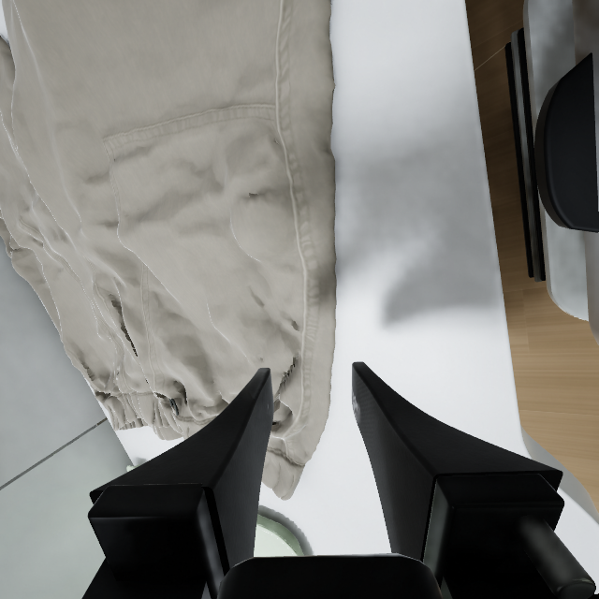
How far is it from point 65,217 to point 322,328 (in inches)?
9.80

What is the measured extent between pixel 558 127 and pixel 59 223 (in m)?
0.442

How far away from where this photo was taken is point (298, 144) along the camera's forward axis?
116mm

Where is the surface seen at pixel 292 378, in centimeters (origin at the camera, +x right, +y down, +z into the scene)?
(-0.5, 5.6, 17.5)

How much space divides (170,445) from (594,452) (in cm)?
111.7

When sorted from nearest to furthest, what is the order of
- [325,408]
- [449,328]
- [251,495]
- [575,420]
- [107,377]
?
[251,495], [449,328], [325,408], [107,377], [575,420]

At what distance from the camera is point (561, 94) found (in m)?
0.201

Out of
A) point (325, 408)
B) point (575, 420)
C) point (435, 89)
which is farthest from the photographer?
point (575, 420)

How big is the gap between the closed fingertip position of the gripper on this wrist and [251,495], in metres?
0.053

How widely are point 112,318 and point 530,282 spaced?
2.924 ft

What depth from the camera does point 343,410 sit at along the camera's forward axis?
17.4 cm

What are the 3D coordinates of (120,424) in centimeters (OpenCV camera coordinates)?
(-25.7, 17.9, 35.8)

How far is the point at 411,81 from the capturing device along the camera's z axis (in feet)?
0.322

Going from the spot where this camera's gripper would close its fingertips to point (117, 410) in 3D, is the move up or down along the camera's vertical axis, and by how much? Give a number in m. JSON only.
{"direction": "down", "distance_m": 0.120}

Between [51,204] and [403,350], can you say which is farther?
[51,204]

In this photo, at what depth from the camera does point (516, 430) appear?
0.408ft

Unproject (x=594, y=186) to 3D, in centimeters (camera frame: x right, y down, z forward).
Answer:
(24.9, -9.5, 21.0)

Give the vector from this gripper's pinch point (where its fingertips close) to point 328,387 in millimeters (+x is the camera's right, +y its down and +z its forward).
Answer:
(14, 22, 51)

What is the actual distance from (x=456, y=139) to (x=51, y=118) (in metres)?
0.260

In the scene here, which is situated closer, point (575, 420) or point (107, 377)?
point (107, 377)

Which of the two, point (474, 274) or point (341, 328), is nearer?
point (474, 274)

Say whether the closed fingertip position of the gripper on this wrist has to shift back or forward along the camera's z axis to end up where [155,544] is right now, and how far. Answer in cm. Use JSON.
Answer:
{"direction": "back", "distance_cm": 7.4}

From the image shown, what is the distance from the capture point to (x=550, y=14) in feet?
0.939

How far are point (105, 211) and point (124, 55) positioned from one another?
105mm

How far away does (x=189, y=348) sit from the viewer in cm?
21.2

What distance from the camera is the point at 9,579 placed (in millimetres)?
339

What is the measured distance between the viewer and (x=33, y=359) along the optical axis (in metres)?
0.390
